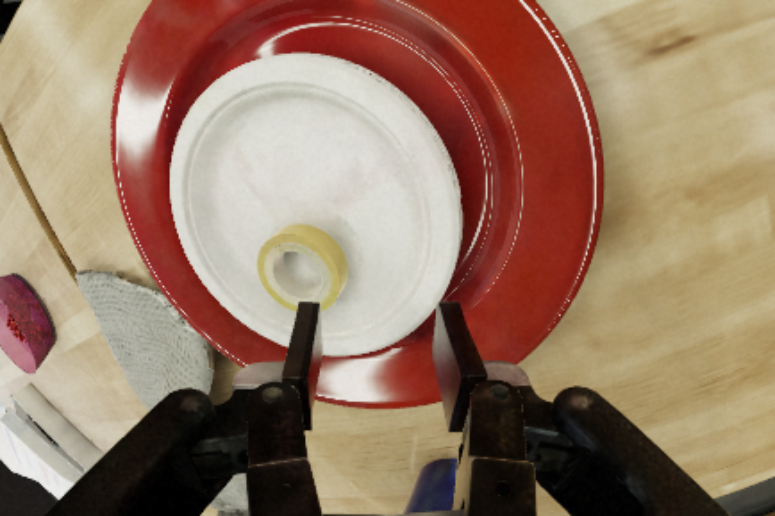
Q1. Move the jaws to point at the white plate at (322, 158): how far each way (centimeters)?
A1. left: 2.4 cm / up: 3.4 cm

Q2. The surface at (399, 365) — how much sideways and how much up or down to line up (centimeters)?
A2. right: 1.5 cm / down: 7.6 cm

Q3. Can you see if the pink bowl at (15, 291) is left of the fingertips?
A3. yes

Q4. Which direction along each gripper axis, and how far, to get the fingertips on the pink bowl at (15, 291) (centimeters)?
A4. left: 36.3 cm / down: 11.1 cm / forward: 18.3 cm

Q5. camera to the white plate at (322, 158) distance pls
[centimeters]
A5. 19.8 cm

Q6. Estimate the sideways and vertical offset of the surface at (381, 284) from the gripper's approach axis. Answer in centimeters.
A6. right: 0.4 cm / down: 2.8 cm

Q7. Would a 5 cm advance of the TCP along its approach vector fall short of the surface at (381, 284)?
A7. yes

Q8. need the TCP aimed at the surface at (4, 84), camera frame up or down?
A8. up

